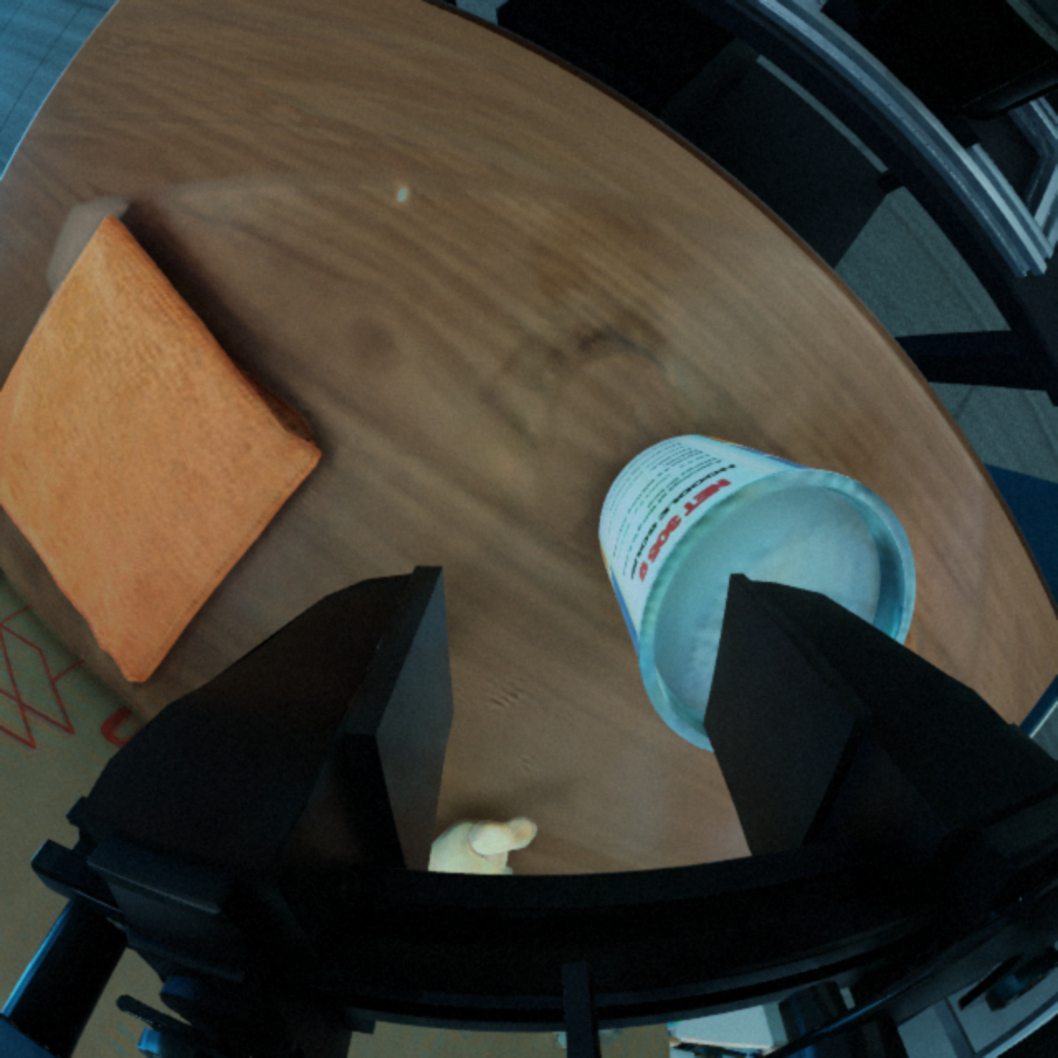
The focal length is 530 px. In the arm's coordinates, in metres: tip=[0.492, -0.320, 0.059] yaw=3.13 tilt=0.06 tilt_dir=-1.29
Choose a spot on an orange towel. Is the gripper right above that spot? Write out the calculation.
Orange towel: at (199, 458)
Spot straight below the gripper: (557, 497)
Error right in the picture ≈ -0.125 m
Error up in the picture ≈ 0.016 m
Picture right, in the arm's axes = (cos(yaw), sin(yaw)) = (cos(3.13), sin(3.13)) = (-1.000, 0.012)
Picture up, in the arm's axes = (-sin(yaw), cos(yaw)) = (-0.012, -1.000)
Move = error right × picture right + error up × picture up = -0.125 × (-1.000, 0.012) + 0.016 × (-0.012, -1.000) = (0.125, -0.018) m
Goal = tip + move = (0.492, -0.320) + (0.125, -0.018) = (0.617, -0.338) m
Length of the move = √(0.125² + (-0.018)²) = 0.126 m
Lined up (within 0.02 m)? 0.126 ≥ 0.02, so no
